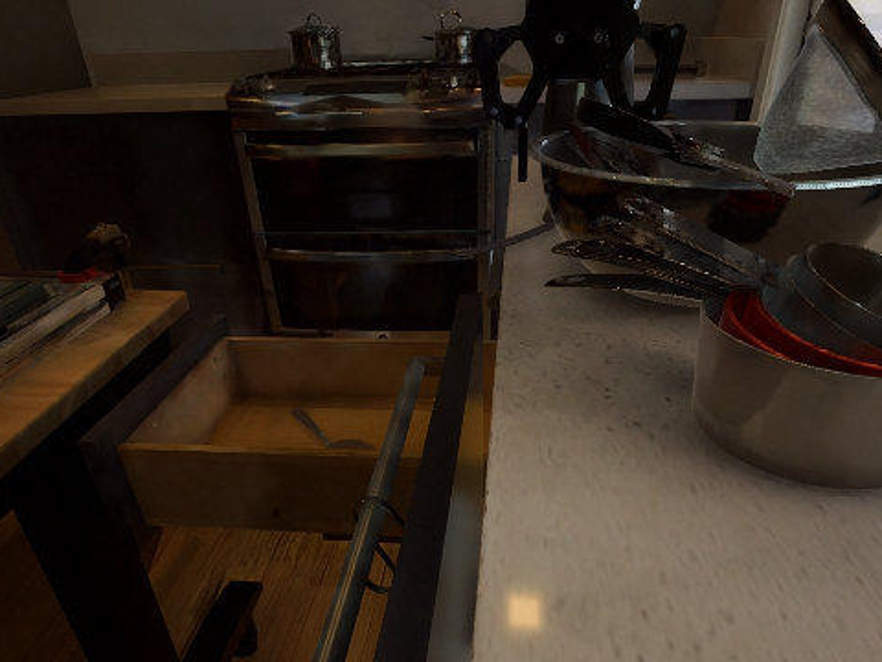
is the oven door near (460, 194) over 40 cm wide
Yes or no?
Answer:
no
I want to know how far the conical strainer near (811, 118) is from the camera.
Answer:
around 27.7 cm
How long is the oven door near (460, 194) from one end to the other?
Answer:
around 74.0 cm
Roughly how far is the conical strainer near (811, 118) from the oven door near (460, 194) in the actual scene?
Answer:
around 159.0 cm
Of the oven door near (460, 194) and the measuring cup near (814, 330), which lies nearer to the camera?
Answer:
the measuring cup
